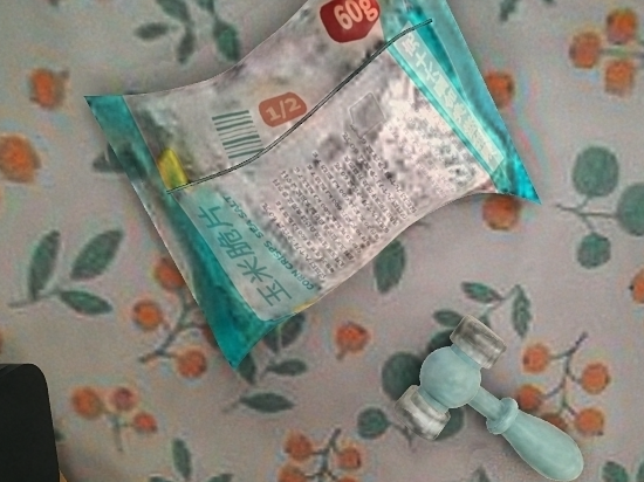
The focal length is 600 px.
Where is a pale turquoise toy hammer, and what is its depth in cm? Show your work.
Location: (546, 443)
Opposite edges: (425, 359), (574, 479)
Apparent size = √((574 - 425)² + (479 - 359)²) = 191 px
True size ≈ 12.5 cm
Distance from the camera = focal length · true size / apparent size = 600 · 12.5 / 191 = 39.3 cm
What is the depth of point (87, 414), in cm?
40.6
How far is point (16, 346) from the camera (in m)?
0.395
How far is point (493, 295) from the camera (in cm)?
38.6
